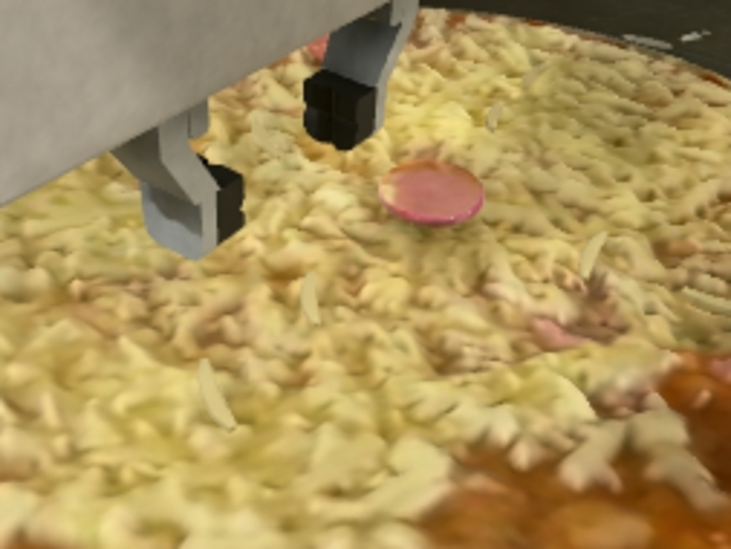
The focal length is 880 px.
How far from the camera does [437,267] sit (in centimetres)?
26.5

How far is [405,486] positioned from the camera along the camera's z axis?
0.194 metres

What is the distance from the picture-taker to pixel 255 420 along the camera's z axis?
0.719ft

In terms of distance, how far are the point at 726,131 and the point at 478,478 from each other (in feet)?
0.673

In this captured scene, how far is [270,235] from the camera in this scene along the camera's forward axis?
10.81 inches

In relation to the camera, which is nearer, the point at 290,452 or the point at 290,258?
the point at 290,452

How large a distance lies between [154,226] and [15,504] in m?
0.063

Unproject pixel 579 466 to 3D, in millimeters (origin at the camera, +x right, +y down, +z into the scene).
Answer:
(49, 43, 202)

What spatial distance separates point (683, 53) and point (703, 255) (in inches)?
7.20

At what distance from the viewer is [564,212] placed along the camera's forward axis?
0.284 meters

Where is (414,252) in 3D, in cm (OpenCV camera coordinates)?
(1.5, -0.7, 27.0)

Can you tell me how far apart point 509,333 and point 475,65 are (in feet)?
0.534

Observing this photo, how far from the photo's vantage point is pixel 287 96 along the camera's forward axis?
0.335 meters

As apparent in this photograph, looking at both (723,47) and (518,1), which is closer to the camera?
(723,47)

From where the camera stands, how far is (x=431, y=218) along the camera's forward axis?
10.59 inches

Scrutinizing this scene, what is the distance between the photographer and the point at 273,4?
0.555 ft

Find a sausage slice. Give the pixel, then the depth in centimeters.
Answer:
(446,206), 27.4 centimeters

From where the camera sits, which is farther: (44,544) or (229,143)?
(229,143)
